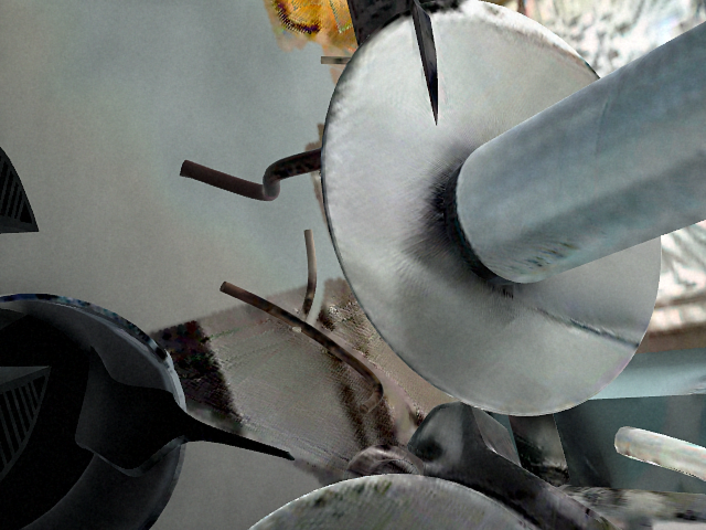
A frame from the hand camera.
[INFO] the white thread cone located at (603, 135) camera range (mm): 175
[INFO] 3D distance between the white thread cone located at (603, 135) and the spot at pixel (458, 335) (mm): 69
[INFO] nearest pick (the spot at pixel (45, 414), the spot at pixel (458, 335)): spot at pixel (458, 335)
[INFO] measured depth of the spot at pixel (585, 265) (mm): 250
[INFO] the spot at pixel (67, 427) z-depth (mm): 284
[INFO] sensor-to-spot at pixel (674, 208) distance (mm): 173
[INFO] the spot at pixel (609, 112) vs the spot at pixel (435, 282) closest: spot at pixel (609, 112)
